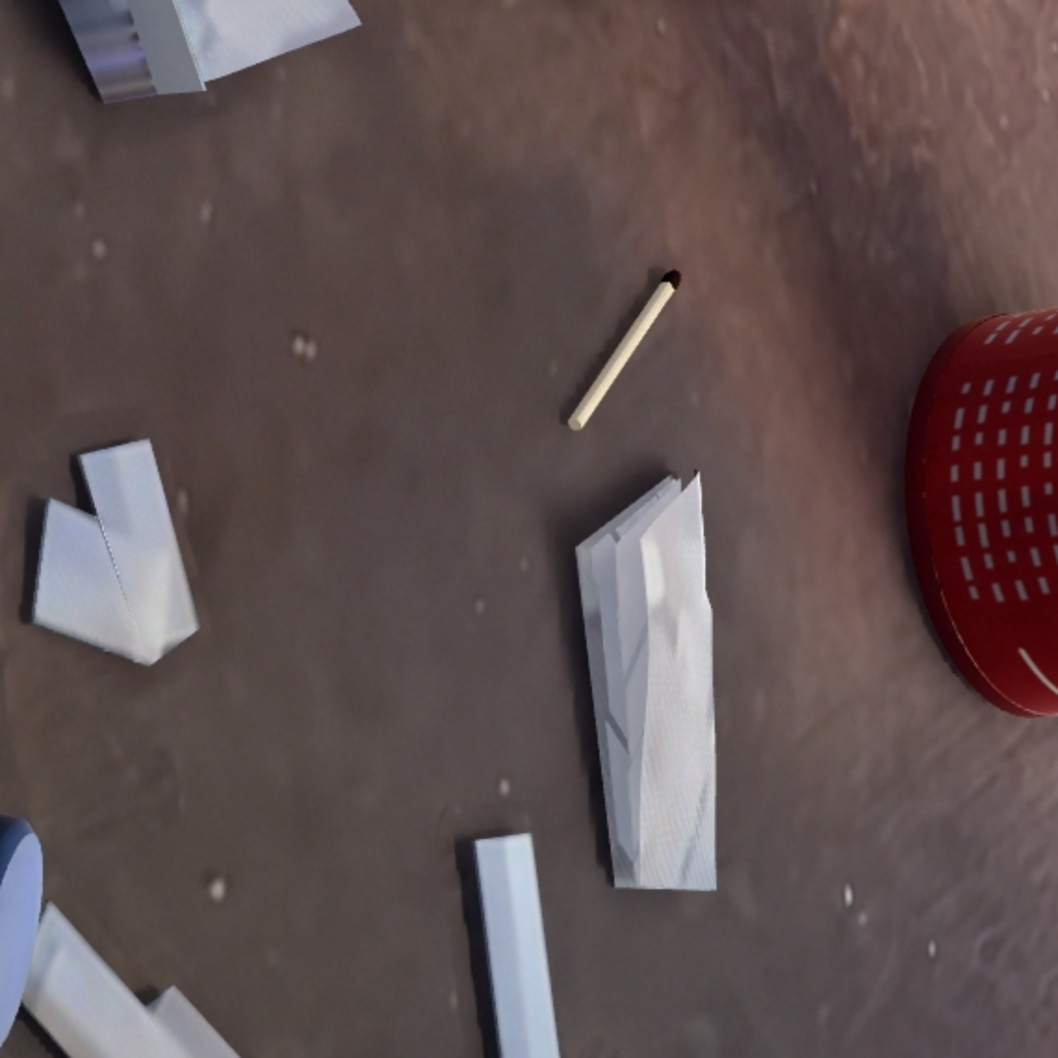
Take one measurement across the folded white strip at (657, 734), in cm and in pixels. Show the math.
True size ≈ 5.8 cm
Endpoints: (636, 501), (671, 888)
Size in pixels = √((671 − 636)² + (888 − 501)²) = 389 px
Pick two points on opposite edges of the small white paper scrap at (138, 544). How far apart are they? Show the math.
True size ≈ 2.9 cm
Endpoints: (112, 447), (168, 651)
Size in pixels = √((168 − 112)² + (651 − 447)²) = 212 px
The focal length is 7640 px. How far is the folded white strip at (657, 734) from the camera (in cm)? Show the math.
Distance = focal length × true size ÷ size in pixels = 7640 × 5.8 ÷ 389 = 113.9 cm
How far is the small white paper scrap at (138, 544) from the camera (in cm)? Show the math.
Distance = focal length × true size ÷ size in pixels = 7640 × 2.9 ÷ 212 = 104.5 cm
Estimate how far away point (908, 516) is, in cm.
119.4
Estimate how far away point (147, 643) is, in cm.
103.0
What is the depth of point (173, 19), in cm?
102.1
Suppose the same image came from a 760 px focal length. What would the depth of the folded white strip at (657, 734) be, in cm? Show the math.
Distance = focal length × true size ÷ size in pixels = 760 × 5.8 ÷ 389 = 11.3 cm
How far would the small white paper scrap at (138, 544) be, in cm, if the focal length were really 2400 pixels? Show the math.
Distance = focal length × true size ÷ size in pixels = 2400 × 2.9 ÷ 212 = 32.8 cm
